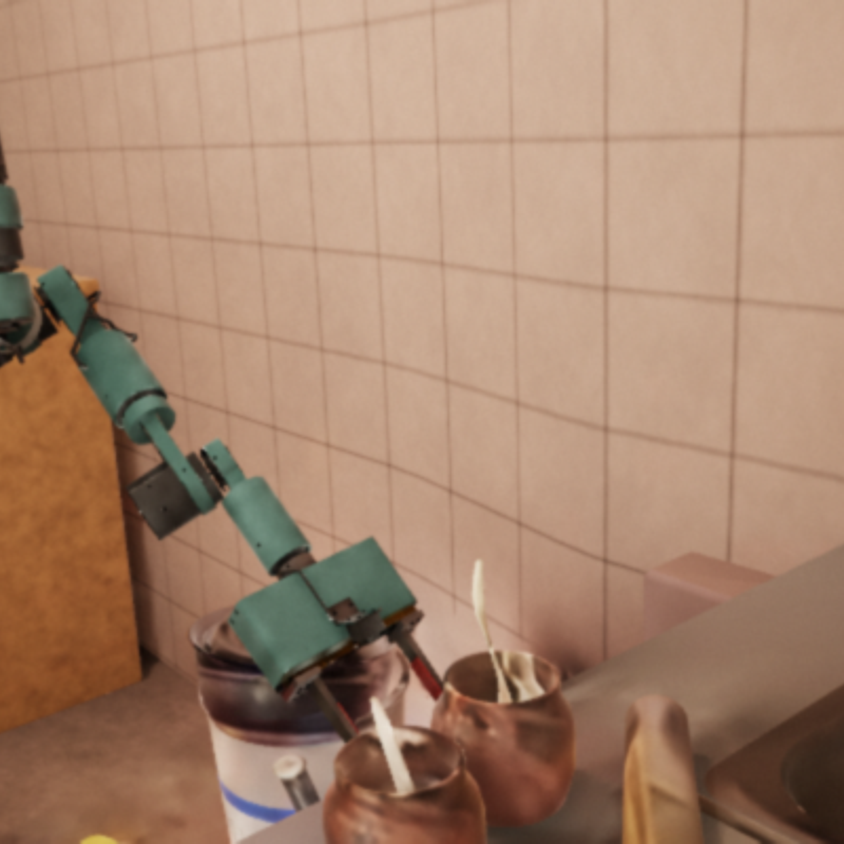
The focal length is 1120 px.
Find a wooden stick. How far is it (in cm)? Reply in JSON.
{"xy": [661, 741], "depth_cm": 64.1}
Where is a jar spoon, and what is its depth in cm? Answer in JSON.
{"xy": [378, 716], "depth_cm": 51.1}
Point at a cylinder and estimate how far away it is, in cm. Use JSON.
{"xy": [294, 764], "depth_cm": 118.3}
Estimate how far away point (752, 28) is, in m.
1.036
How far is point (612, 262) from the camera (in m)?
1.211
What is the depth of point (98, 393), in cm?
110.8
